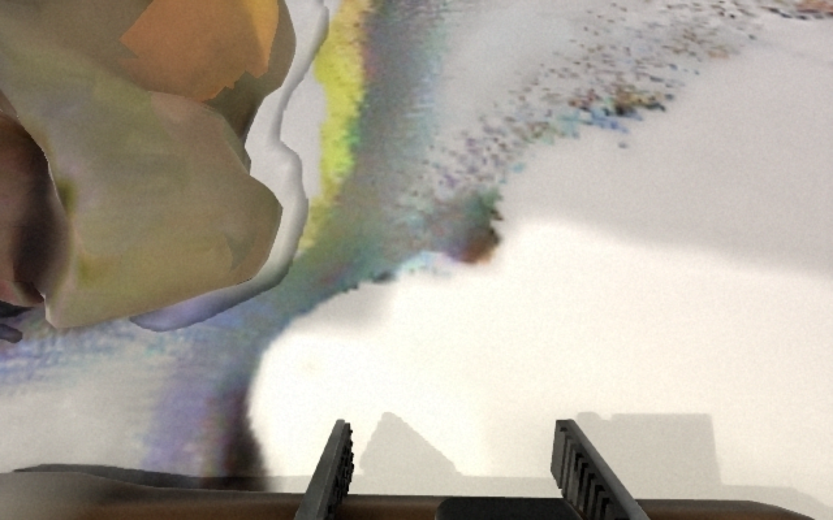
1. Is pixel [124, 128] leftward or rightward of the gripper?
Left.
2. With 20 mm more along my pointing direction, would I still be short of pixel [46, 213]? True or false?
True.
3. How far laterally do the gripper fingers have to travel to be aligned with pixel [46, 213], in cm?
17.7 cm left.
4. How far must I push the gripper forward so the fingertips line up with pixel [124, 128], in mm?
33 mm.
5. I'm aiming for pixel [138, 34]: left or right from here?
Left.
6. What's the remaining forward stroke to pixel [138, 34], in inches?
2.5 in.
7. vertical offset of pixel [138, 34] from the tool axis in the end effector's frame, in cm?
17.0 cm up.
